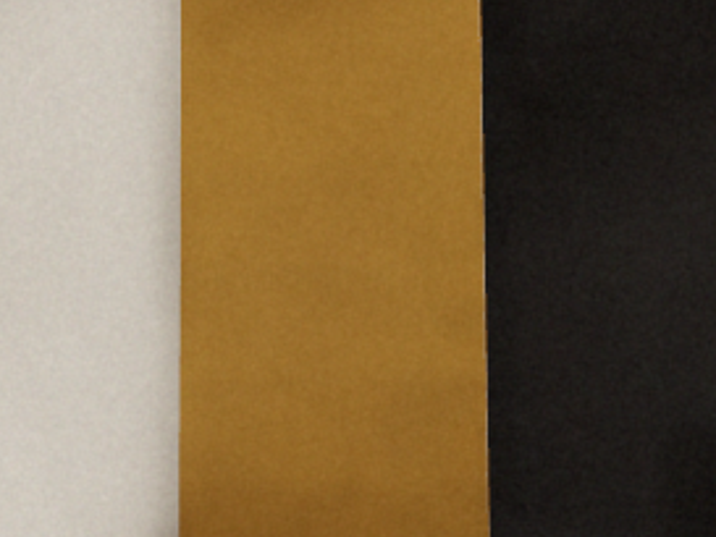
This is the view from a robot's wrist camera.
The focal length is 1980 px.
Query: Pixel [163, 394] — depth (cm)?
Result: 11.5 cm
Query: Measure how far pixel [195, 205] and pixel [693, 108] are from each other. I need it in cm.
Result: 9.0 cm
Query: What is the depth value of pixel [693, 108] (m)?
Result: 0.191 m
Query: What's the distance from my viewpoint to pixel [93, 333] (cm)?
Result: 11.8 cm
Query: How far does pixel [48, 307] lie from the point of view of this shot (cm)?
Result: 12.0 cm
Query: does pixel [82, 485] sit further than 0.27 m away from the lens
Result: No
